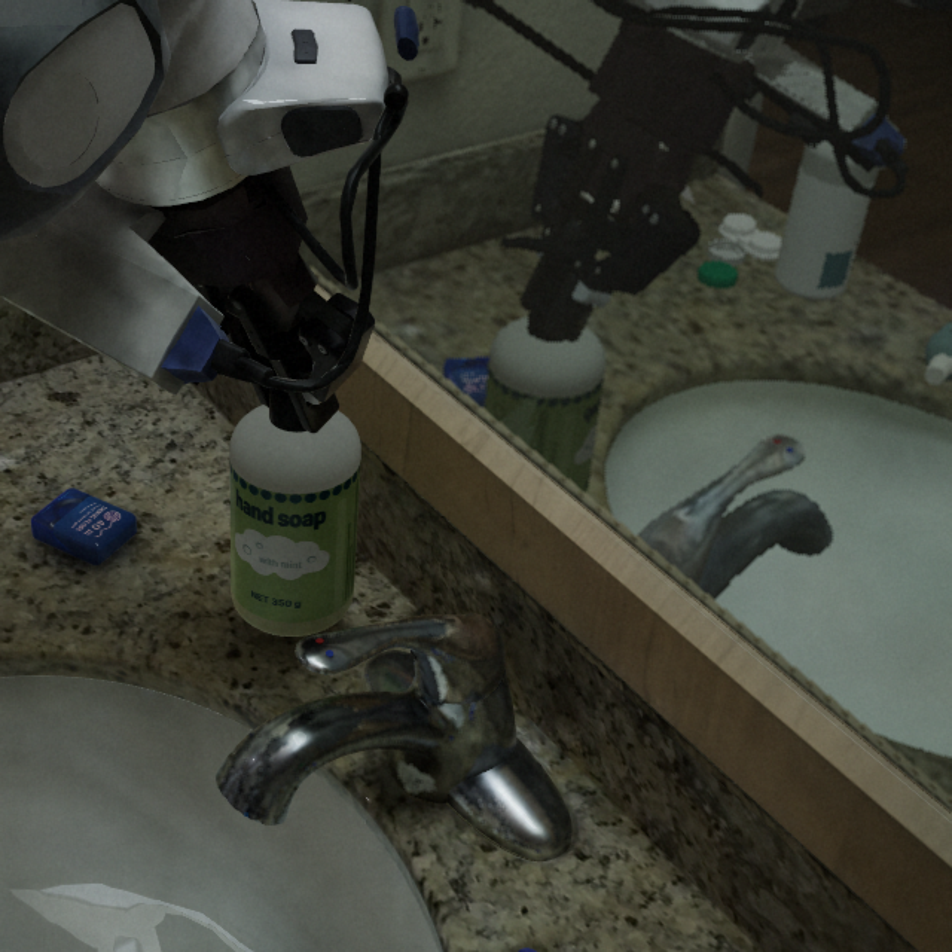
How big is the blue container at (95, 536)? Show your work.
Physical size ≈ 5.3 cm
Opposite edges: (43, 507), (123, 544)
Size in the image = √((123 - 43)² + (544 - 507)²) = 88 px
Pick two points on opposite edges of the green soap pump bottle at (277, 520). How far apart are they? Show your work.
Physical size ≈ 6.6 cm
Opposite edges: (230, 520), (356, 520)
Size in the image = 356 - 230 = 126 px
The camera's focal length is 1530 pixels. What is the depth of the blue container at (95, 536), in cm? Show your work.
Distance from the camera = focal length × physical size / size in the image = 1530 × 5.3 / 88 = 92.1 cm
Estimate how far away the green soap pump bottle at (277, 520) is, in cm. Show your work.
Distance from the camera = focal length × physical size / size in the image = 1530 × 6.6 / 126 = 80.1 cm
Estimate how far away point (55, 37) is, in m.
0.482
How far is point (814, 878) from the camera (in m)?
0.675
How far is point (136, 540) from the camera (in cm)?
92.1
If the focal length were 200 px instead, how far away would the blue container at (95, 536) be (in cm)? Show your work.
Distance from the camera = focal length × physical size / size in the image = 200 × 5.3 / 88 = 12.0 cm
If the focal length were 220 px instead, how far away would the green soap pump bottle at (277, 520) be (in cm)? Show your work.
Distance from the camera = focal length × physical size / size in the image = 220 × 6.6 / 126 = 11.5 cm
